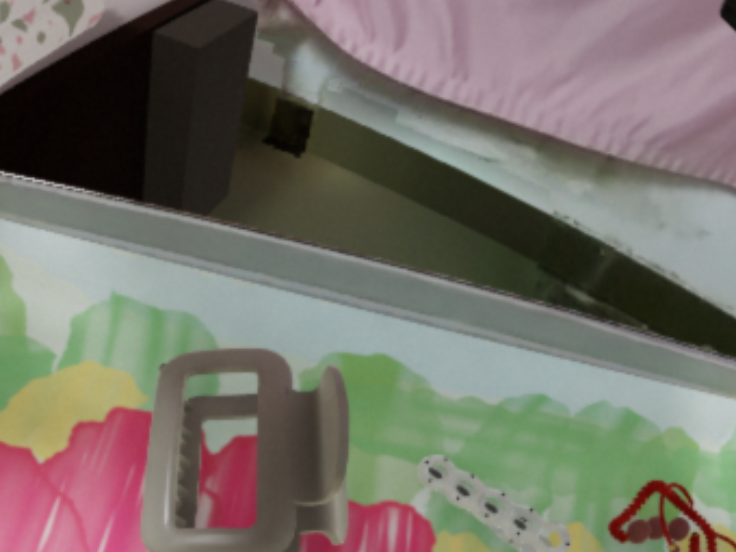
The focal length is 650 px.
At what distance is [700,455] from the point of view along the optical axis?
0.800 feet

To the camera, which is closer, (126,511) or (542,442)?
(126,511)

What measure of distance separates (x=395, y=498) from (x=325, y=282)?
0.251ft

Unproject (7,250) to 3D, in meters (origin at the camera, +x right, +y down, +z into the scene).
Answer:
(-0.126, -0.009, 0.202)

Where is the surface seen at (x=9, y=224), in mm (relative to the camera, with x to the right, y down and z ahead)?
(-124, -18, 201)

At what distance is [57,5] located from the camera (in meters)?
0.74

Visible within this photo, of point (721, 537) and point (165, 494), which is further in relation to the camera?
point (721, 537)

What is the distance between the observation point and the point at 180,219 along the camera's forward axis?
0.21 m

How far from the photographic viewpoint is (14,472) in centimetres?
16.1

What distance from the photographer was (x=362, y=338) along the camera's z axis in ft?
0.73

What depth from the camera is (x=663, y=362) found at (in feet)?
0.79

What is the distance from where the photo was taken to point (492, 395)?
23.1 cm

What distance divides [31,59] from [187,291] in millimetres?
692

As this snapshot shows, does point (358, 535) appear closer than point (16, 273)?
Yes

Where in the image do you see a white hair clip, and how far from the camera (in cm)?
[540, 548], 18.3 cm

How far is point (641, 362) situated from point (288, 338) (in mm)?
139

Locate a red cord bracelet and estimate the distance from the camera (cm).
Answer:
(641, 533), 20.0 cm

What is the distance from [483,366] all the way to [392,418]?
0.04m

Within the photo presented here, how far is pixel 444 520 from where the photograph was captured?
0.639 feet
